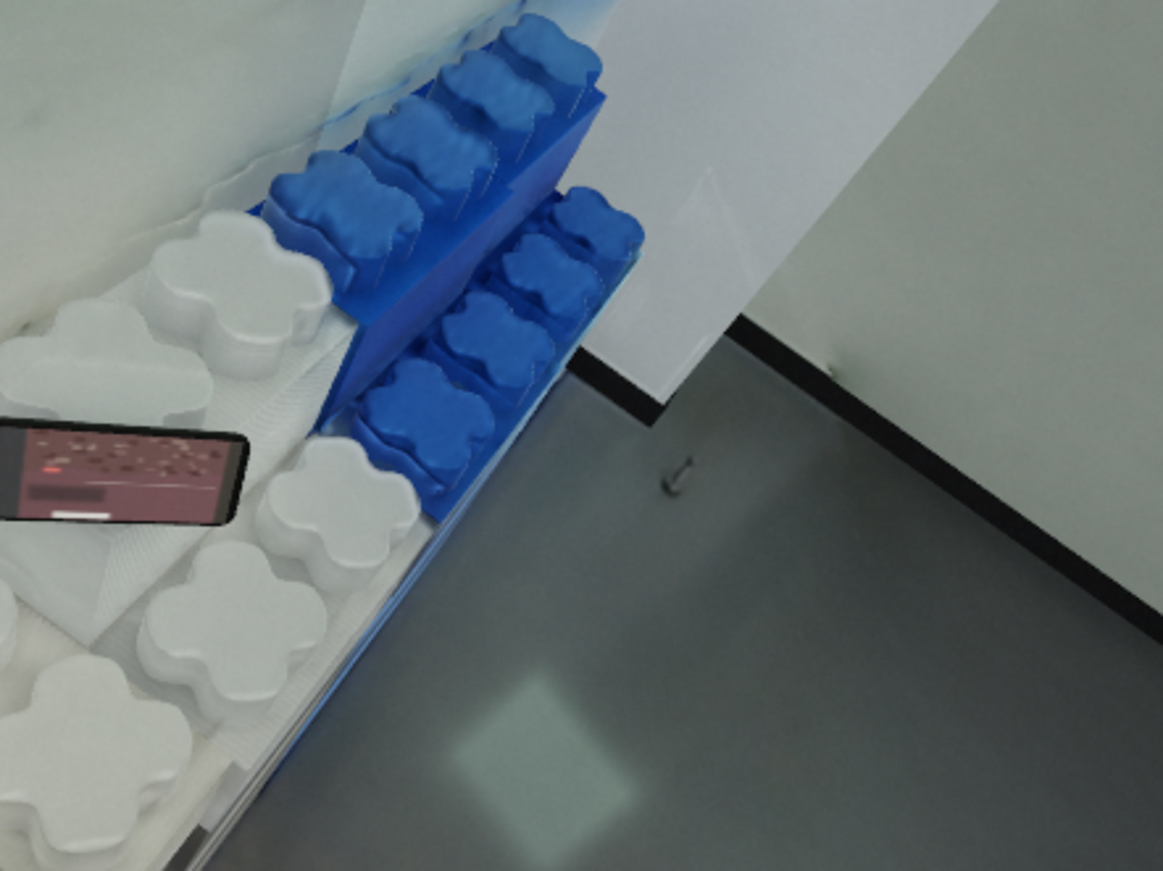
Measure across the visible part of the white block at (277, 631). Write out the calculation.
True span ~ 15.3 cm
Edge pixels: (184, 559), (331, 673)
Span in pixels = sqrt((331 - 184)**2 + (673 - 559)**2) = 186 px
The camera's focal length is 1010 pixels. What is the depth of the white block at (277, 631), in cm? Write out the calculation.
Distance from the camera = focal length * true span / span in pixels = 1010 * 15.3 / 186 = 83.1 cm
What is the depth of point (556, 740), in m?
1.765
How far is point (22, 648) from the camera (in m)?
0.735
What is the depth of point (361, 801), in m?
1.562
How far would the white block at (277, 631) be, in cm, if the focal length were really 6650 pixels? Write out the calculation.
Distance from the camera = focal length * true span / span in pixels = 6650 * 15.3 / 186 = 547.0 cm
